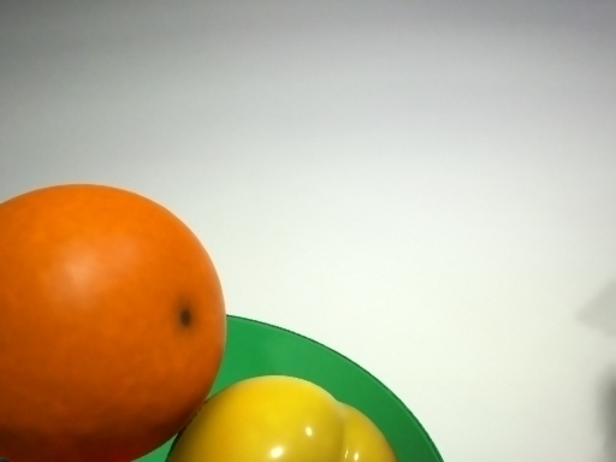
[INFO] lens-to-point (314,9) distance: 763 mm
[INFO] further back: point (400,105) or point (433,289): Point (400,105)
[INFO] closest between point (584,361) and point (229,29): Point (584,361)
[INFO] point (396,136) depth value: 544 mm
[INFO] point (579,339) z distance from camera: 374 mm
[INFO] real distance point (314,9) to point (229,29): 94 mm
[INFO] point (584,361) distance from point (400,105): 271 mm
